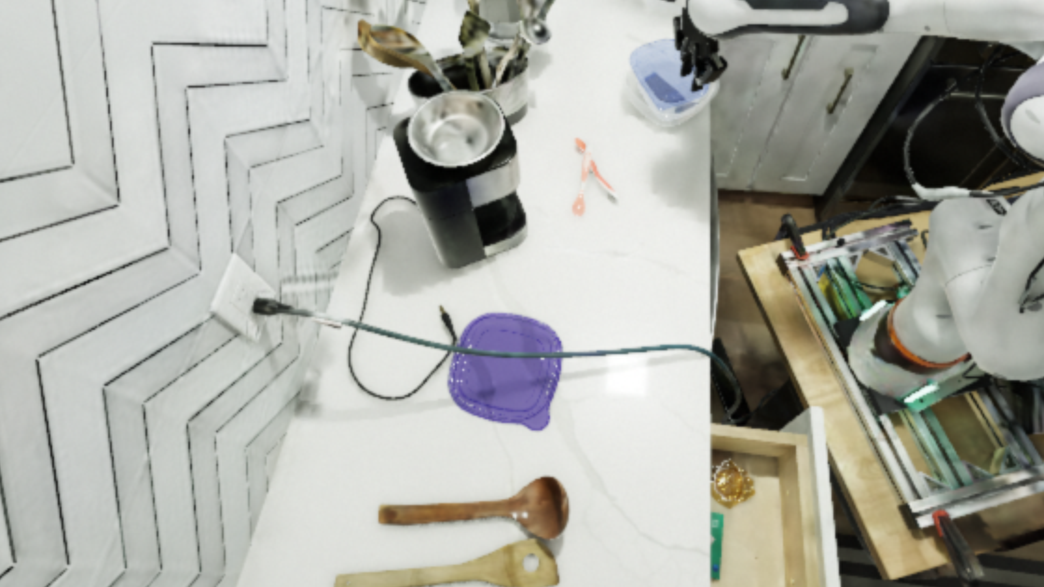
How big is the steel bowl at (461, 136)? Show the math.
Physical span ≈ 13.3 cm
Opposite edges: (408, 128), (502, 128)
Apparent span = 502 − 408 = 94 px
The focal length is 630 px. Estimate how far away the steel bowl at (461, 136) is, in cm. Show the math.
Depth = focal length × physical span ÷ apparent span = 630 × 13.3 ÷ 94 = 89.1 cm
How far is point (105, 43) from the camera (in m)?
0.56
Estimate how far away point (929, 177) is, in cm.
177.9
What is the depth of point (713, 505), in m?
1.05
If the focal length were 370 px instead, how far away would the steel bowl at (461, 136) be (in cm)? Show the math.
Depth = focal length × physical span ÷ apparent span = 370 × 13.3 ÷ 94 = 52.4 cm
